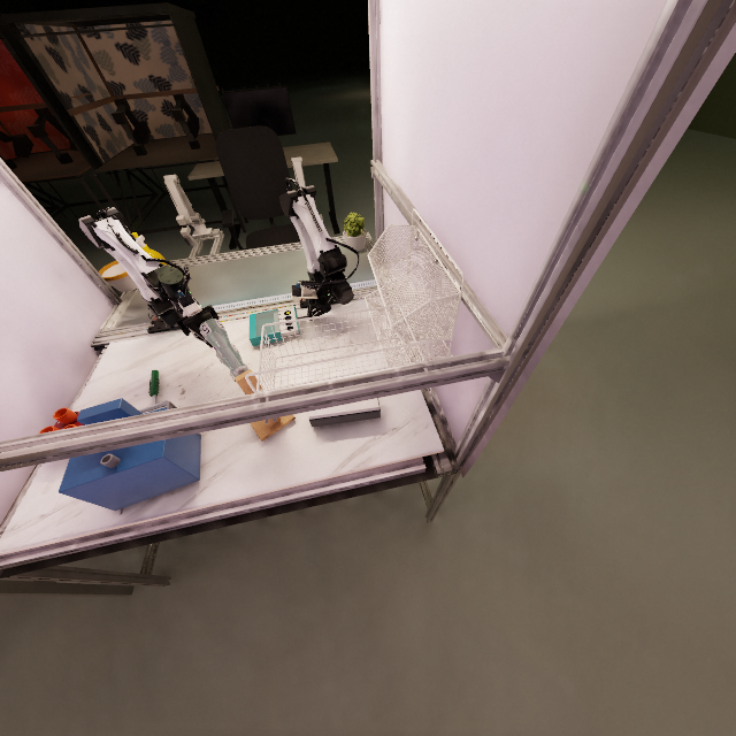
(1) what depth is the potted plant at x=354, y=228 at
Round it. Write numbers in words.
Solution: One hundred thirty-three centimetres
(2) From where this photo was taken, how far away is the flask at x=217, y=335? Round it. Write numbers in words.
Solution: Sixty-three centimetres
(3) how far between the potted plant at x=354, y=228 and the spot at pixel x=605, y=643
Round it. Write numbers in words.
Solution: One hundred ninety-five centimetres
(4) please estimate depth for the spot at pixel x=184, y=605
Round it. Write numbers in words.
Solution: One hundred fifteen centimetres
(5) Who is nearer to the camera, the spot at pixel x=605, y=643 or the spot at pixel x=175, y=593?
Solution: The spot at pixel x=605, y=643
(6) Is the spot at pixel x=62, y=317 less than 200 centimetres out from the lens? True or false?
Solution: True
